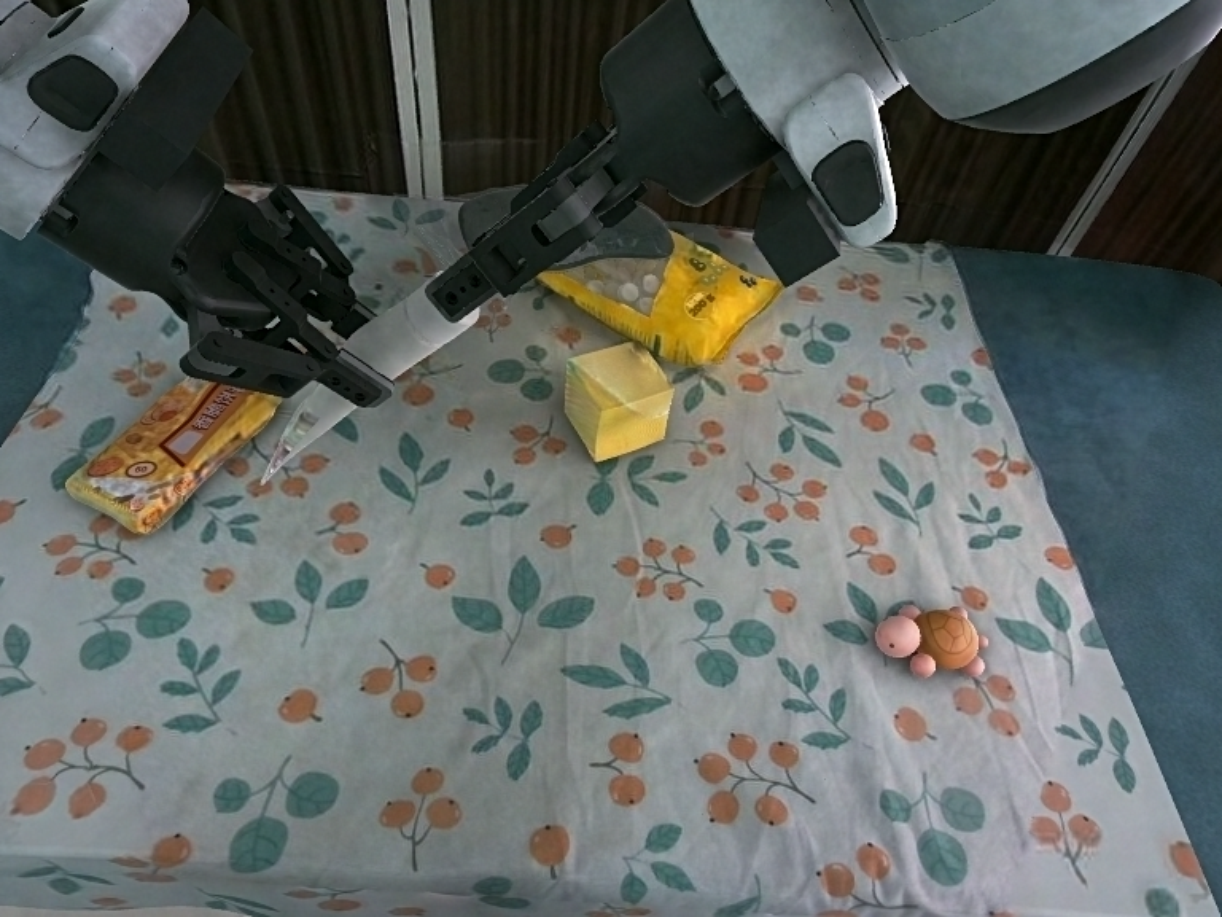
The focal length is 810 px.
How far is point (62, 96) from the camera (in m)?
0.310
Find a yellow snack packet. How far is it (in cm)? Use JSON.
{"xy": [204, 429], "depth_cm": 67.3}
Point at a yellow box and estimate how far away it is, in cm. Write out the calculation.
Location: (600, 386)
Edges: (604, 349), (634, 450)
Size in pixels = √((634 - 604)² + (450 - 349)²) = 105 px
Physical size ≈ 9.4 cm
Depth = focal length × physical size / size in pixels = 810 × 9.4 / 105 = 72.5 cm
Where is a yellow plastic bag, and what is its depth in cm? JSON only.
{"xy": [700, 298], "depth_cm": 80.1}
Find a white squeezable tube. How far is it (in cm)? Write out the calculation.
Location: (385, 341)
Edges: (374, 318), (408, 368)
Size in pixels = √((408 - 374)² + (368 - 318)²) = 60 px
Physical size ≈ 3.2 cm
Depth = focal length × physical size / size in pixels = 810 × 3.2 / 60 = 43.2 cm
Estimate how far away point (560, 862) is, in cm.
50.8
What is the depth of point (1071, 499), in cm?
73.8
